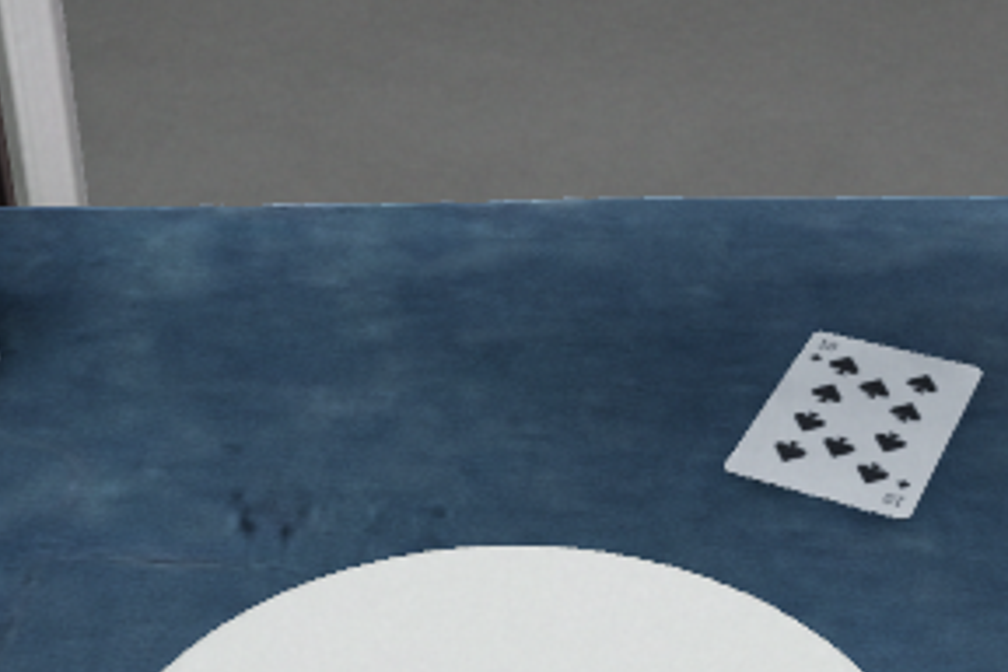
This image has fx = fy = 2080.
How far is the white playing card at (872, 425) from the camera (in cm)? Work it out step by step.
Actual size ~ 5.5 cm
Edge pixels: (770, 398), (944, 445)
Size in the image = sqrt((944 - 770)**2 + (445 - 398)**2) = 180 px
Distance = focal length * actual size / size in the image = 2080 * 5.5 / 180 = 63.6 cm
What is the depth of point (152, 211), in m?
0.727
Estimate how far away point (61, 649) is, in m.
0.541
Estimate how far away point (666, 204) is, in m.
0.738
